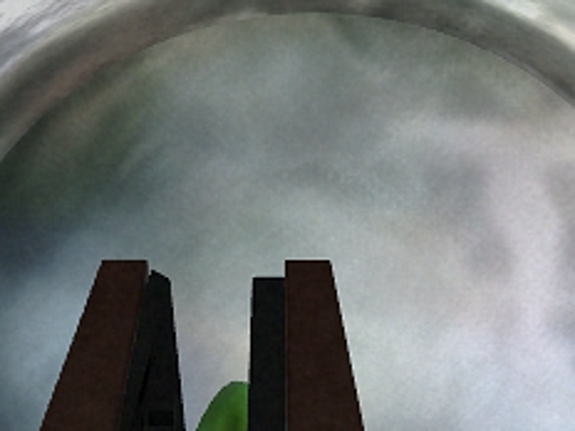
the camera and point (x=152, y=154) less than 0.09 meters apart?
no
Judging from the image, how far is point (x=177, y=60) from point (x=152, y=154) in metres?
0.016 meters
Check whether the distance from the camera to point (x=524, y=11) exceeds 0.3 meters.
no
What distance separates point (x=491, y=404) from point (x=323, y=120) in metres?
0.063 meters
From the camera, how far is point (x=122, y=117) in metres?
0.148 meters
Judging from the image, how far is point (x=524, y=11) from point (x=122, y=117) in metres?
0.064 meters
What's the range from the camera to point (x=204, y=13) in metres?
0.142 meters
